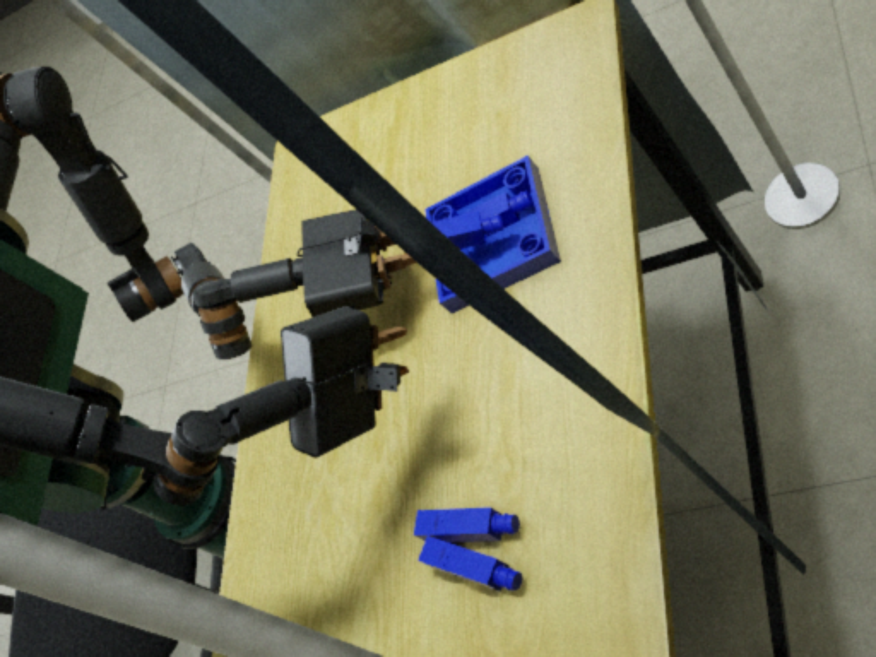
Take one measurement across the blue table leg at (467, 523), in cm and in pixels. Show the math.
True size: about 3.9 cm
Edges: (467, 508), (467, 542)
Apparent size = 542 - 508 = 34 px
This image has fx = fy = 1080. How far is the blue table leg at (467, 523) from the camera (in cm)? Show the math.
Depth = focal length * true size / apparent size = 1080 * 3.9 / 34 = 123.9 cm
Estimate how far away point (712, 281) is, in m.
2.071
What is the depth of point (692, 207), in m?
1.789
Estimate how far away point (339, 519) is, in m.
1.334
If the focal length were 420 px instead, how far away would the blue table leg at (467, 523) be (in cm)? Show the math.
Depth = focal length * true size / apparent size = 420 * 3.9 / 34 = 48.2 cm
